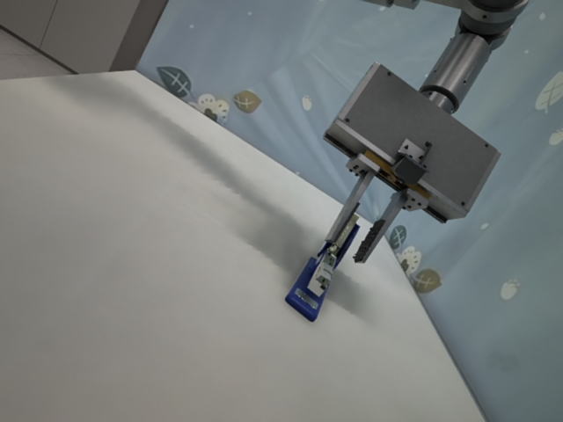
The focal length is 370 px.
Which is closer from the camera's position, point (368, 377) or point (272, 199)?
point (368, 377)

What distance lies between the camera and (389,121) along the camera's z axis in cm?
36.9

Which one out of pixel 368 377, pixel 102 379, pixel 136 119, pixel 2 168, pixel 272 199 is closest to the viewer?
pixel 102 379

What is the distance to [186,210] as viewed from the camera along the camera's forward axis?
391 mm

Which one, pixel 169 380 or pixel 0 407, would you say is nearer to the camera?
pixel 0 407

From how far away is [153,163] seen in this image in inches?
17.18

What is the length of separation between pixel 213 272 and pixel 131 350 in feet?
0.39

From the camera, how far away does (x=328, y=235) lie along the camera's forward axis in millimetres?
373

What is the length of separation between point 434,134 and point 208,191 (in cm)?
26.8

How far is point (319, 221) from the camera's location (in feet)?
2.05

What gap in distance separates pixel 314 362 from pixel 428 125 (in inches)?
10.10

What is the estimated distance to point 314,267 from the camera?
415mm

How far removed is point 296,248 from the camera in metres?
0.48

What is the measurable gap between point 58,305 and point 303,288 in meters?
0.23

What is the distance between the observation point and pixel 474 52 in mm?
392

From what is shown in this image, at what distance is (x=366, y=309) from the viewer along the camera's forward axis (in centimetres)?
45.1

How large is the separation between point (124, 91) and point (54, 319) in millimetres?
468

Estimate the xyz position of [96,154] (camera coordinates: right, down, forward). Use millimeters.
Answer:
(-189, -58, 376)

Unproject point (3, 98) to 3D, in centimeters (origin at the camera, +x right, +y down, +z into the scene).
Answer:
(-27.1, -11.0, 35.9)

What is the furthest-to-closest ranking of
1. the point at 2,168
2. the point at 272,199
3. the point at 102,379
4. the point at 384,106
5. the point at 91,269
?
the point at 272,199, the point at 384,106, the point at 2,168, the point at 91,269, the point at 102,379

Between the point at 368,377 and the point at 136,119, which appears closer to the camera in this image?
the point at 368,377

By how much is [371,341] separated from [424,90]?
281 millimetres

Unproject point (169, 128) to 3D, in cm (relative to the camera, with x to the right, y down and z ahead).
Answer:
(-17.2, -12.6, 56.4)
